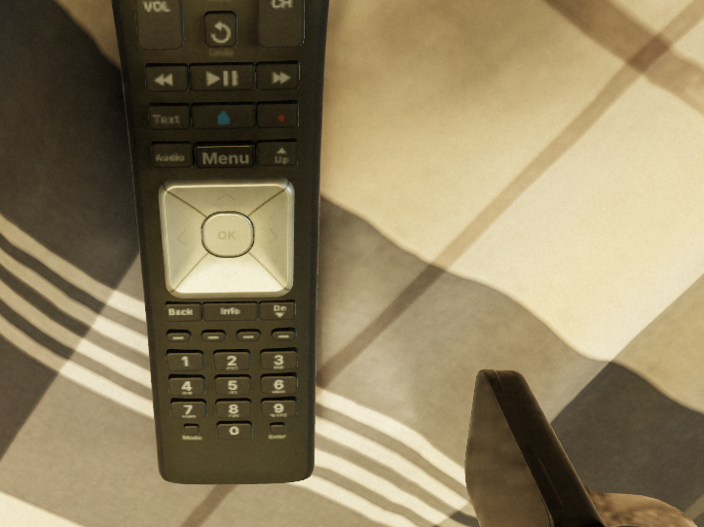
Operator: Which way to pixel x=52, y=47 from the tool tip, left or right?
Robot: left
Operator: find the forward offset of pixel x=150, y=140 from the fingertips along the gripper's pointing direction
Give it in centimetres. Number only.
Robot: 7.9
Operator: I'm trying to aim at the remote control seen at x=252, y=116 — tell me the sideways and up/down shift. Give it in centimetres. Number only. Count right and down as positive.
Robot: [0.8, -2.5]
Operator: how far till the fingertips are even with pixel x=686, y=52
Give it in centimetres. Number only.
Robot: 9.4
